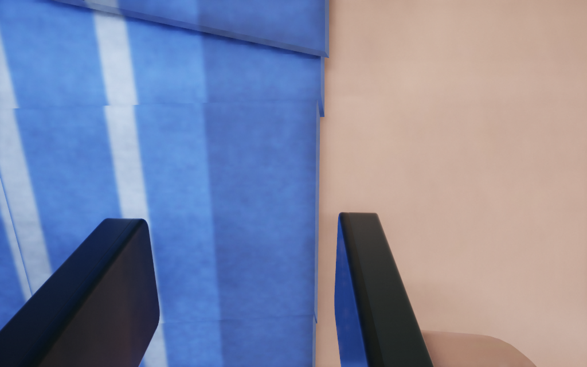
Quick one: depth of the spot at pixel 242,190, in inches? Reply in plain English.
It's 4.3 inches away.
Camera-to-spot at pixel 328,352 range, in inches? Reply in plain English.
The camera is 5.3 inches from the spot at pixel 328,352.
Estimate the real-world distance between the spot at pixel 242,190 and the spot at pixel 453,329. (in inches) Reply in plain English.
Roughly 3.2 inches.
How much distance lies between the spot at pixel 277,175 and the spot at pixel 319,87, point to point, in inches? Reply in plain English.
About 0.9 inches.
